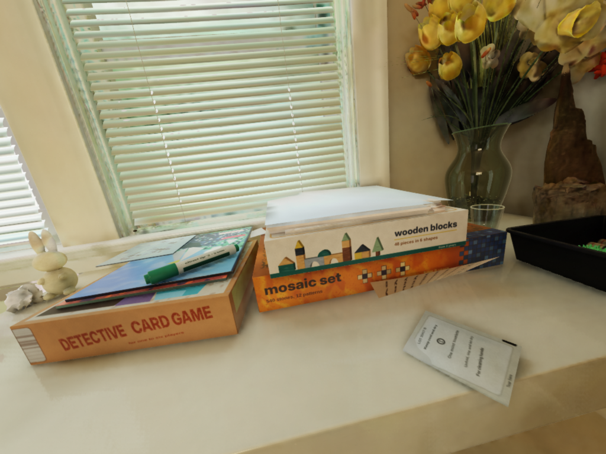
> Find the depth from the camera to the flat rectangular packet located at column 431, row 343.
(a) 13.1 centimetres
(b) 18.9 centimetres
(b)
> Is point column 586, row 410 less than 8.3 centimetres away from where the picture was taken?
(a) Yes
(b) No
(b)
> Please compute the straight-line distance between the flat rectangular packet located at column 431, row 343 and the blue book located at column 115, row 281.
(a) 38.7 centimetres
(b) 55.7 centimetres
(a)
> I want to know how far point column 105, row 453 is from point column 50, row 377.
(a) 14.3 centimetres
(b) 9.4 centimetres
(a)
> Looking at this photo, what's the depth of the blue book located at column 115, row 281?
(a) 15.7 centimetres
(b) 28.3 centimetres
(b)
